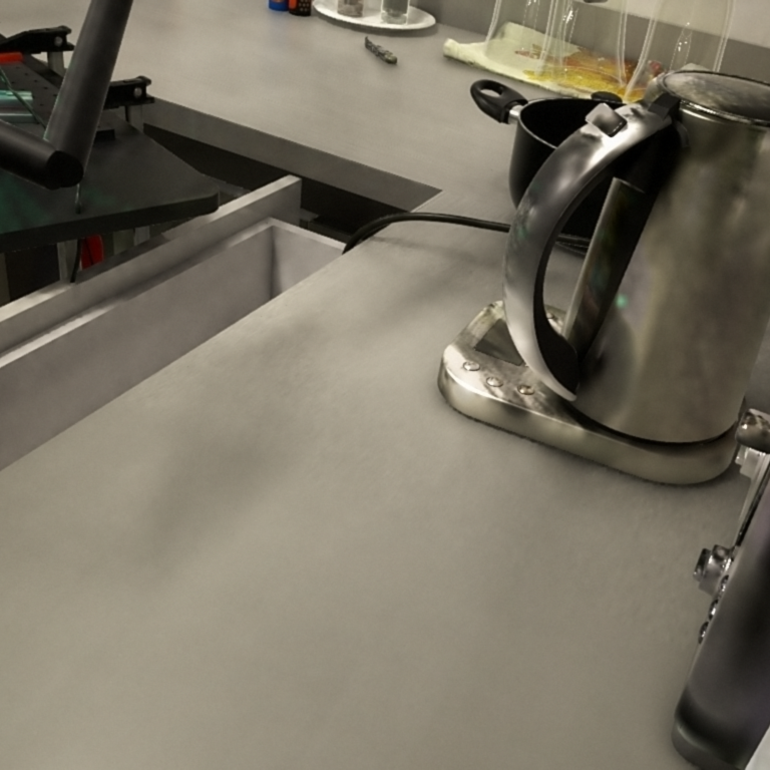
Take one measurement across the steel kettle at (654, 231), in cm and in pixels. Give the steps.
Actual span ≈ 24.5 cm
Endpoints: (589, 421), (709, 71)
Apparent span = √((709 − 589)² + (421 − 71)²) = 370 px
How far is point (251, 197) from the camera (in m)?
1.053
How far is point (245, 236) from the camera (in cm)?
103.2
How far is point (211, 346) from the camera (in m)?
0.705
